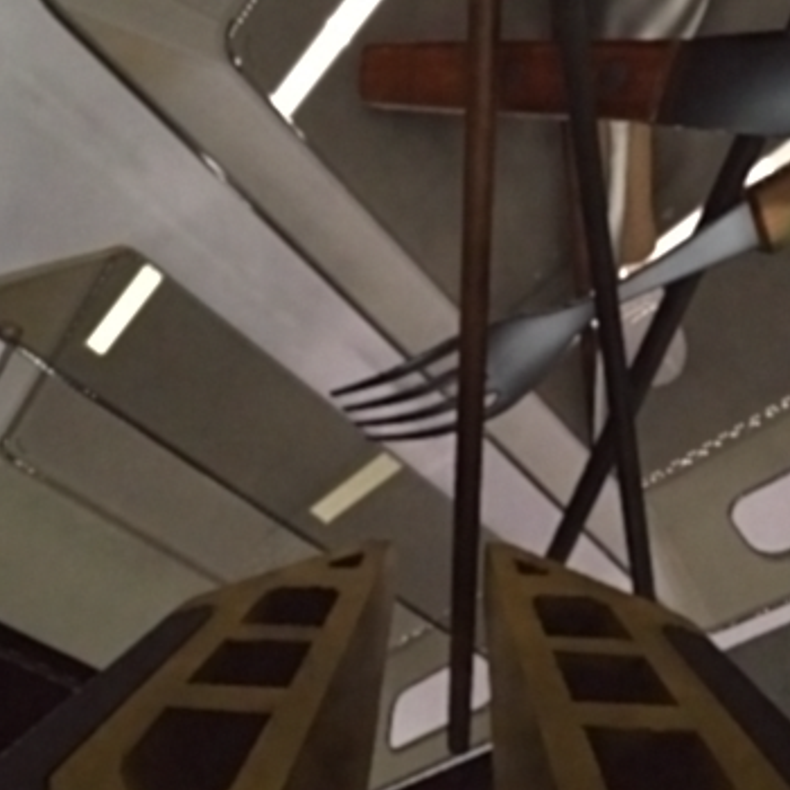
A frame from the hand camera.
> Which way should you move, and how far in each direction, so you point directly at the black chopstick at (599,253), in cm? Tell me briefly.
Just 3.2cm to the right and 5.6cm up.
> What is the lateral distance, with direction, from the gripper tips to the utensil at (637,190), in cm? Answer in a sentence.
That's 6.2cm to the right.
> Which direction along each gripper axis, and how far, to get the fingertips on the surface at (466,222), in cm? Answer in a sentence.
It's 0.4cm to the right, 6.2cm up and 3.3cm forward.
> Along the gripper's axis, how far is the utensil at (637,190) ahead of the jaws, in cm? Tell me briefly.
Around 9.8cm forward.
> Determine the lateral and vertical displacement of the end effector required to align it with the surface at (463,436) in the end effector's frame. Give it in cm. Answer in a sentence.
The alignment correction needed for the surface at (463,436) in the end effector's frame is 0.4cm to the right and 2.3cm up.
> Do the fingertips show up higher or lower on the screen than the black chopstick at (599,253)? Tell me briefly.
In the photo, the fingertips appear lower than the black chopstick at (599,253).
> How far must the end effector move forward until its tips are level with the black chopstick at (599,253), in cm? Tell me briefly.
About 2.9cm, forward only.
